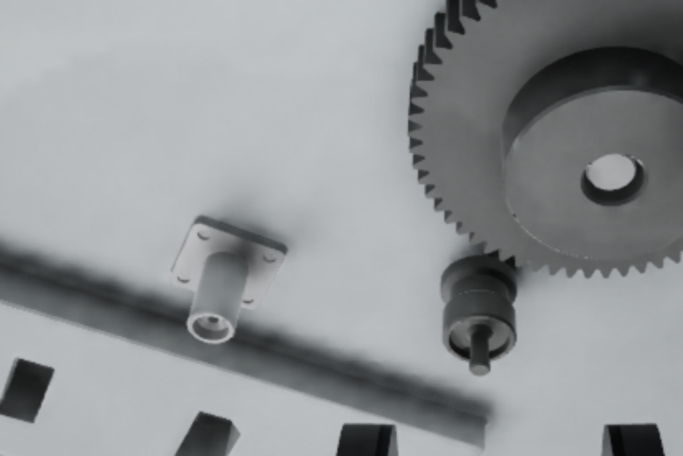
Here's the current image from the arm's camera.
Width across the grooved cylinder located at (468, 318), please. I need it in centimetres. Tell me briefly. Answer: I'd estimate 1.3 centimetres.
What is the true 3D distance from the large grey gear located at (578, 28) to the grooved cylinder located at (468, 318) (centimetres)? Tell me briefly. Answer: About 5.8 centimetres.
Which has the larger distance to the camera, the large grey gear located at (578, 28) or the grooved cylinder located at (468, 318)? Tell me briefly. Answer: The grooved cylinder is further away.
